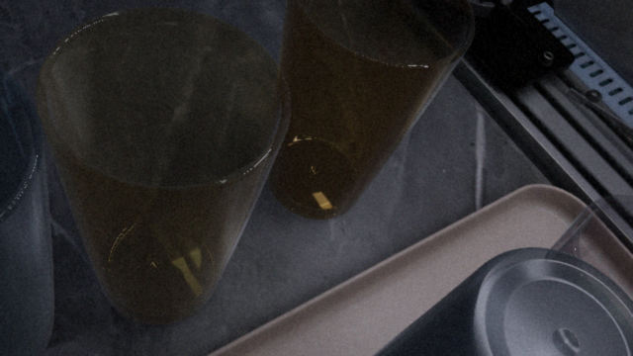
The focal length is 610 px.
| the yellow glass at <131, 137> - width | 81 mm |
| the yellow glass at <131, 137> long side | 115 mm |
